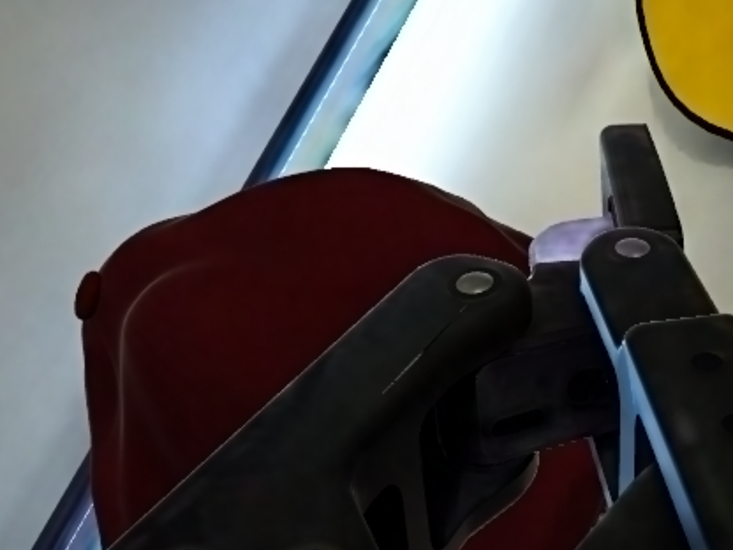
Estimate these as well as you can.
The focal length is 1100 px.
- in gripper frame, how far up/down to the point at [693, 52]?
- 3.9 cm down.
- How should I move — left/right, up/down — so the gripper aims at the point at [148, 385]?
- 12.3 cm left, 8.9 cm down.
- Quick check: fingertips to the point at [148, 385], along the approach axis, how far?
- Approximately 7.1 cm.
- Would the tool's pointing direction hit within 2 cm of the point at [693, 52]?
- No.
